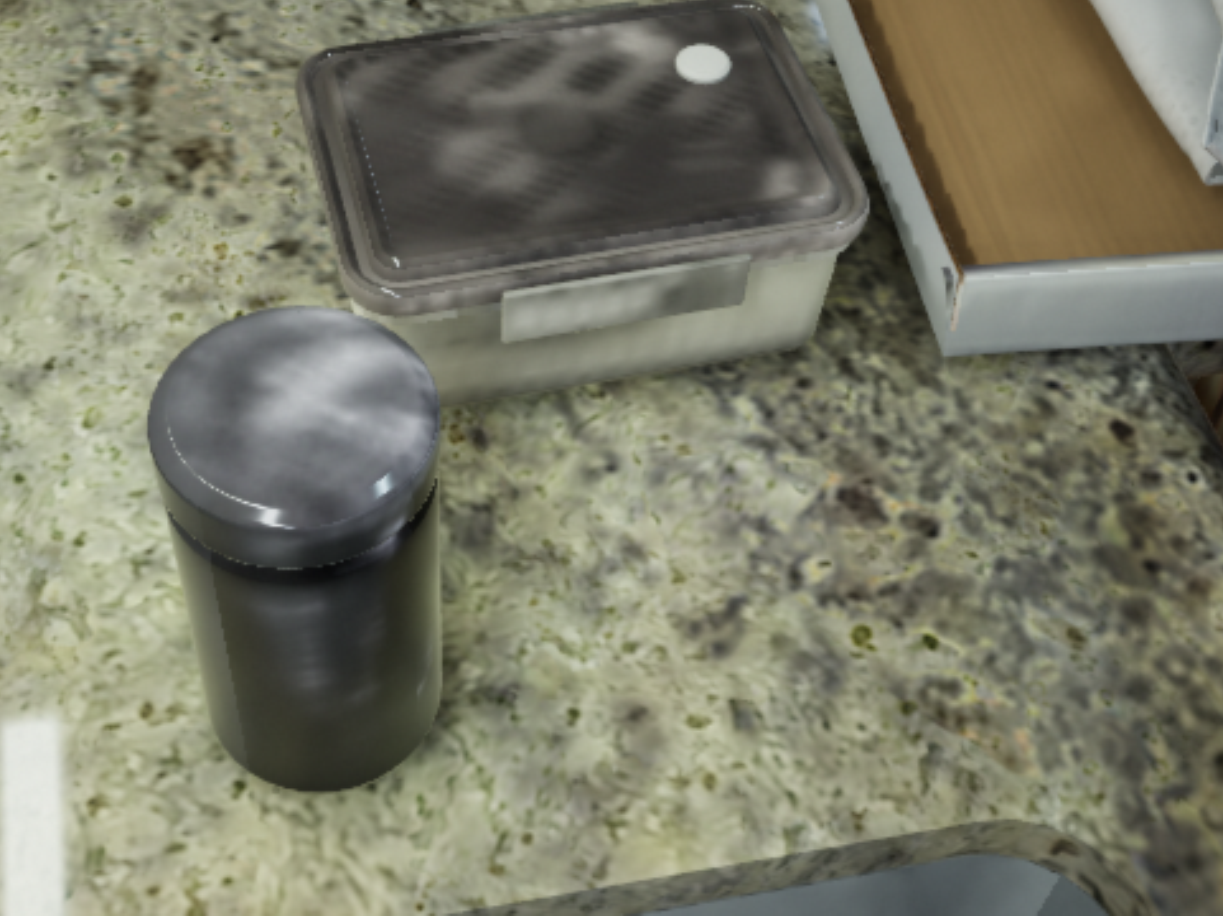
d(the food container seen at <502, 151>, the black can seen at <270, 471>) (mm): 190
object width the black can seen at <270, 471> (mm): 63
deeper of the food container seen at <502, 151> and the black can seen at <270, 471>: food container
